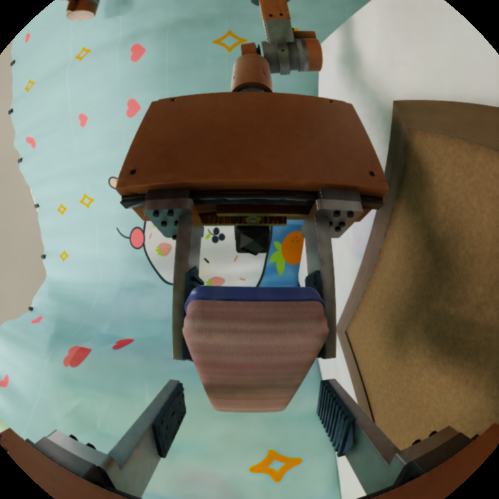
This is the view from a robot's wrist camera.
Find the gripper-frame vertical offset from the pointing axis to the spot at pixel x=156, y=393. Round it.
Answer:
16 cm down
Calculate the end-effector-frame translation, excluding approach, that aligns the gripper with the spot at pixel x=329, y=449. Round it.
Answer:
13 cm to the right, 24 cm down
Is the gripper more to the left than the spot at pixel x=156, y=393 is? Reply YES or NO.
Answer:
NO
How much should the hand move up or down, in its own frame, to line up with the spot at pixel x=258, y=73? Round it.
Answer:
24 cm up
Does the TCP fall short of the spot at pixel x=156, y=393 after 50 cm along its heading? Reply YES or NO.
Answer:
NO
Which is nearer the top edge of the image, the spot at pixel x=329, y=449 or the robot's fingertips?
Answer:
the robot's fingertips
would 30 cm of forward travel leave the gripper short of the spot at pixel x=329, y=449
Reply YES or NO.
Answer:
NO
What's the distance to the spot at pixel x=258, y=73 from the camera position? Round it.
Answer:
15 cm
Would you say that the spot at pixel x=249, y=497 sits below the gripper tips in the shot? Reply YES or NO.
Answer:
YES
